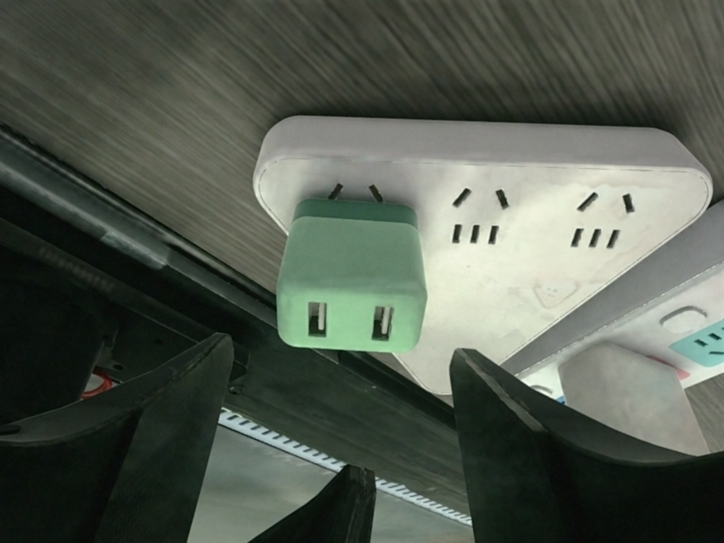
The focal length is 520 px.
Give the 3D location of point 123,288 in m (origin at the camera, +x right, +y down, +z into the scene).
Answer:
(-0.109, 0.008, 0.236)

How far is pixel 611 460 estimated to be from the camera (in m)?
0.066

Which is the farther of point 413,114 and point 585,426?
point 413,114

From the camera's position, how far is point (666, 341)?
235mm

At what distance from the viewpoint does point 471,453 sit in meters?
0.126

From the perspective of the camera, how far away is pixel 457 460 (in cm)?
42.7

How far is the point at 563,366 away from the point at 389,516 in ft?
1.242

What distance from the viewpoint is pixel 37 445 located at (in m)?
0.063

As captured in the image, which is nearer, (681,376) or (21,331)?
(21,331)

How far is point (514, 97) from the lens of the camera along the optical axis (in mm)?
178

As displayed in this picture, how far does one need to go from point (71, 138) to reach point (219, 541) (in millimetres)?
604

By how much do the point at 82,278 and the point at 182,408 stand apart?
14.2 centimetres

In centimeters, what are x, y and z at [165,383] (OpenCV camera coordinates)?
(-3.9, 2.2, 10.3)

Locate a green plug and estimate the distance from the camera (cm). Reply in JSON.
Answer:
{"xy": [363, 277], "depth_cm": 13.8}

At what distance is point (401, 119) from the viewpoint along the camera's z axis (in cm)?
18.4

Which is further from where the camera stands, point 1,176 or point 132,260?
point 132,260

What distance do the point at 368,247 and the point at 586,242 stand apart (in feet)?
0.271

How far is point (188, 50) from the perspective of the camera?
169 mm
